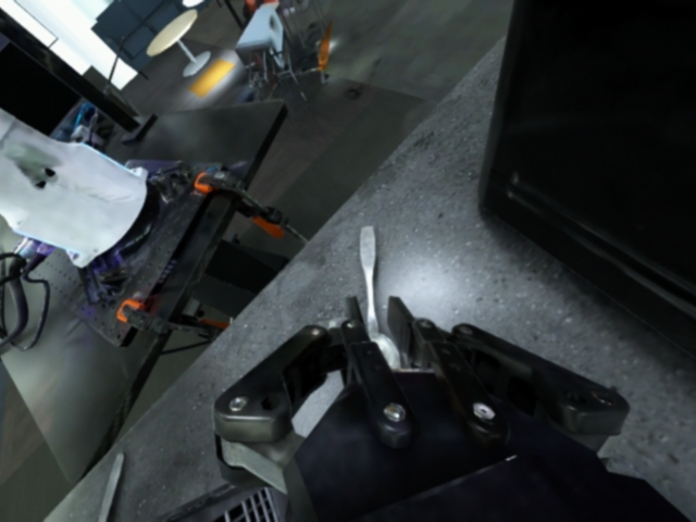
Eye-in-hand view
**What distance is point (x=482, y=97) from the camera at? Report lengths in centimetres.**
Approximately 28.7 centimetres

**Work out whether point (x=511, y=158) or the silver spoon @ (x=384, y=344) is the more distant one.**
The silver spoon @ (x=384, y=344)

